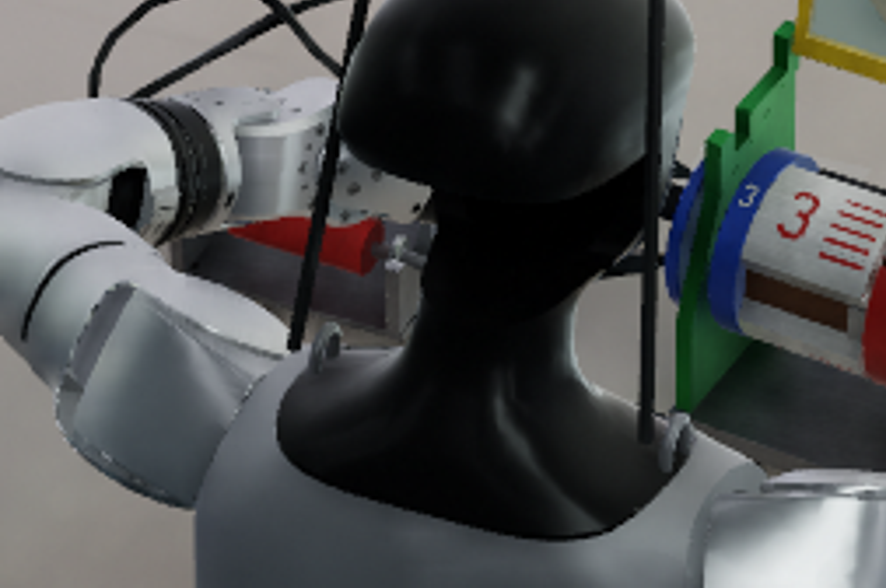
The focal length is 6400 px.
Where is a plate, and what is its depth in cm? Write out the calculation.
Pixel: (849, 243)
Opposite edges: (810, 290), (846, 182)
Apparent span = √((846 − 810)² + (290 − 182)²) = 114 px
Physical span ≈ 5.2 cm
Depth = focal length × physical span / apparent span = 6400 × 5.2 / 114 = 291.9 cm
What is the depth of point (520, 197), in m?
2.297
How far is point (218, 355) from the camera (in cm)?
244.6
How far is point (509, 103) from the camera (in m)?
2.288
